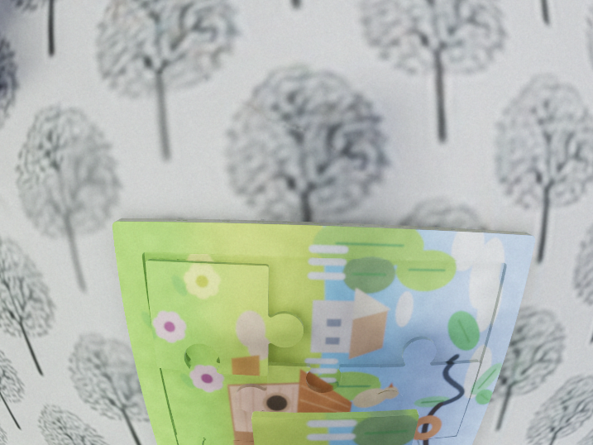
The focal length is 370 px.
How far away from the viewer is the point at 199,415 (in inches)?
5.31

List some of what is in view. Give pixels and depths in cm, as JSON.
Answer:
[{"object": "puzzle board", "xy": [404, 279], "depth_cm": 12.1}]

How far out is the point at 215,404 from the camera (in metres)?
0.133

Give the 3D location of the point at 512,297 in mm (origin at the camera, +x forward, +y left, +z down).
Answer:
(119, -79, 26)

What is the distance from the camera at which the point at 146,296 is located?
0.122m

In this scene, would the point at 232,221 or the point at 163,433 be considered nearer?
the point at 232,221

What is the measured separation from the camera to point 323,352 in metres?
0.128

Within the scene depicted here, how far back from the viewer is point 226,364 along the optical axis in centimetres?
12.5

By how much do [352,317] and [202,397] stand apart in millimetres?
68

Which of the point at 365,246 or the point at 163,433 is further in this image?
the point at 163,433

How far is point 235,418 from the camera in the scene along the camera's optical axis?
0.442ft

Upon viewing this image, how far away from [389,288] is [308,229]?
3.5 cm

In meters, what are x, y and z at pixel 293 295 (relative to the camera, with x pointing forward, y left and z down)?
(0.123, 0.001, 0.024)

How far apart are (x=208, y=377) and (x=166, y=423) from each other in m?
0.036

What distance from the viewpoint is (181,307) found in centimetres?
12.1

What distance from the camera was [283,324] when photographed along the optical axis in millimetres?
122

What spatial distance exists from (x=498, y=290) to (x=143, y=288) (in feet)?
0.417
